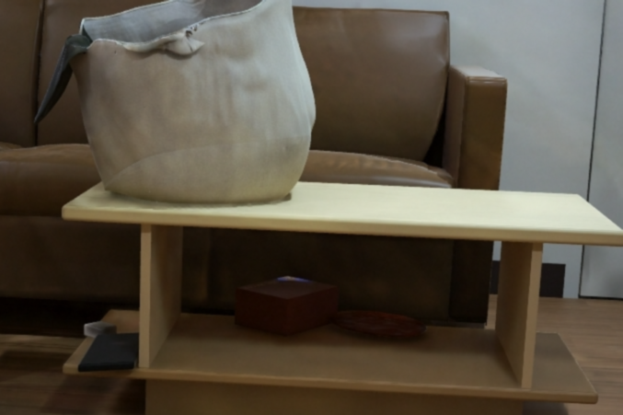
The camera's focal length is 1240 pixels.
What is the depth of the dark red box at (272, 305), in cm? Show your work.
True span ~ 23.8 cm
Edges: (235, 303), (337, 309)
Span in pixels = sqrt((337 - 235)**2 + (309 - 303)**2) = 102 px
Depth = focal length * true span / span in pixels = 1240 * 23.8 / 102 = 289.3 cm
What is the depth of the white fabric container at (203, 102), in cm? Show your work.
True span ~ 46.8 cm
Edges: (80, 102), (314, 102)
Span in pixels = 314 - 80 = 234 px
Depth = focal length * true span / span in pixels = 1240 * 46.8 / 234 = 248.0 cm
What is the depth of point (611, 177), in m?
3.684
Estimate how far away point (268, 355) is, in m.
2.537
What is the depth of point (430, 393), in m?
2.383
